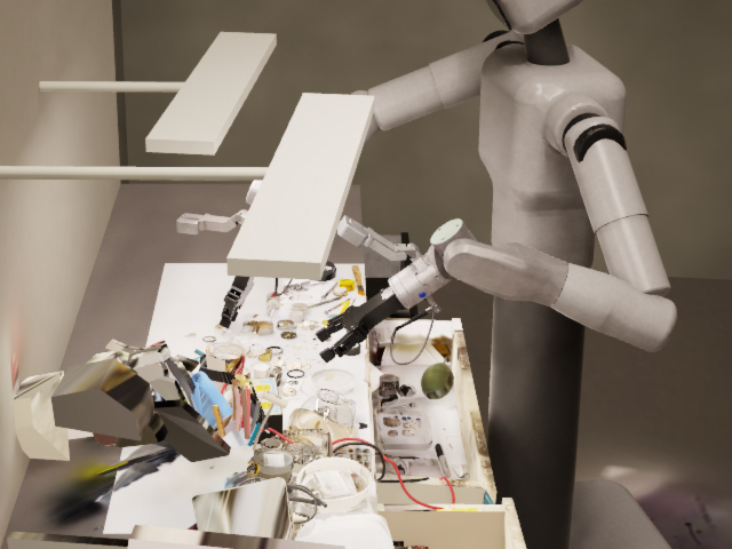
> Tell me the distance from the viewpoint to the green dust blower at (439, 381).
About 3.15 meters.
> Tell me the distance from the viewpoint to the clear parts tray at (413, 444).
About 2.98 meters.
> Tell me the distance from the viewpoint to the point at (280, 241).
About 1.80 meters.
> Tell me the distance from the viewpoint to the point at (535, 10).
About 2.72 meters.
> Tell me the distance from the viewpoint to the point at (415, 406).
About 3.15 meters.
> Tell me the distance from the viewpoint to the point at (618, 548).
About 3.24 meters.
